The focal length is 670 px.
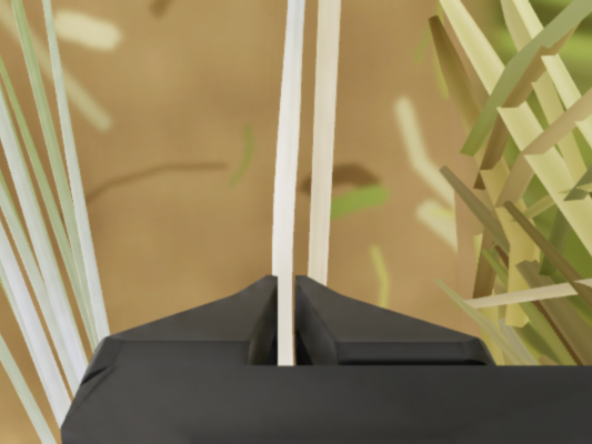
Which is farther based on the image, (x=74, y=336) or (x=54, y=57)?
(x=74, y=336)

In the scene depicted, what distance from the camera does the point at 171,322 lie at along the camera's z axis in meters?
0.092

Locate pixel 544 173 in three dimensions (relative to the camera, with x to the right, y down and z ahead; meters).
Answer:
(0.043, -0.008, 0.117)

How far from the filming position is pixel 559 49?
0.352 feet

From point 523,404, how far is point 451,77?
0.089 meters

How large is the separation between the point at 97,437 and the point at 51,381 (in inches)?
3.99

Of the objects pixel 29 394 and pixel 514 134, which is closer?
pixel 514 134

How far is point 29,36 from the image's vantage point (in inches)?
5.57

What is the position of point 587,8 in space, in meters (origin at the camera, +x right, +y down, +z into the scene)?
(0.041, -0.030, 0.095)

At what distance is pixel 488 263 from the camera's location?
0.491 feet

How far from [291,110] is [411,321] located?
58 millimetres

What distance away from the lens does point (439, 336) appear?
0.084m

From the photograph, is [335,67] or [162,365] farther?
[335,67]

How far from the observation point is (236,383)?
74 mm

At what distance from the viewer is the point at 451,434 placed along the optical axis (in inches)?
2.75

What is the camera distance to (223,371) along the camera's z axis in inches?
2.96
